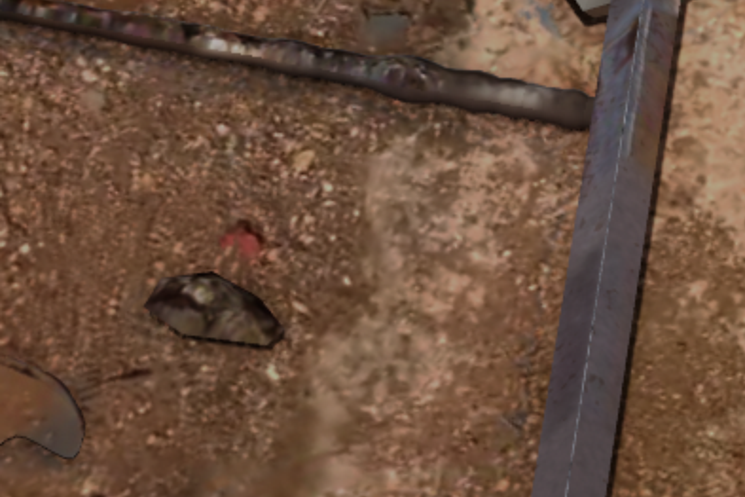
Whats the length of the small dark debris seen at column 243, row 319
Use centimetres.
6 cm.
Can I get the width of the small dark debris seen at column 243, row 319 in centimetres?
My estimate is 3 cm.
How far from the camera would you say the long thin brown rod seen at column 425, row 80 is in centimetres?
That's 236 cm.
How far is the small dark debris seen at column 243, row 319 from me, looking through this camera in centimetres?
Roughly 229 cm.
